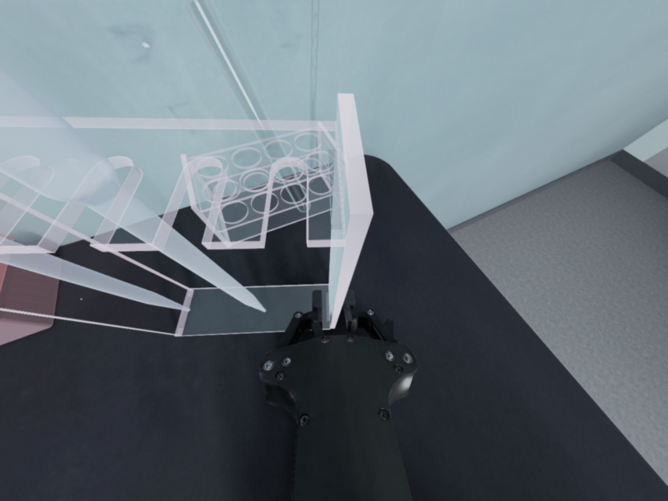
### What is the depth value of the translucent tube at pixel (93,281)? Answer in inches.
Around 4.2 inches.

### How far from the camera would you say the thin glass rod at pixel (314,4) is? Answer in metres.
Around 0.159 metres.

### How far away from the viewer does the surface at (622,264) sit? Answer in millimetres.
Around 1116 millimetres.

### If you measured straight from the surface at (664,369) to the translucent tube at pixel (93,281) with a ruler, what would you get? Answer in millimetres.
Around 1820 millimetres.

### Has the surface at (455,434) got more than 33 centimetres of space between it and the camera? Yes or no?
No.

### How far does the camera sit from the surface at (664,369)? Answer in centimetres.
Around 88.5 centimetres.

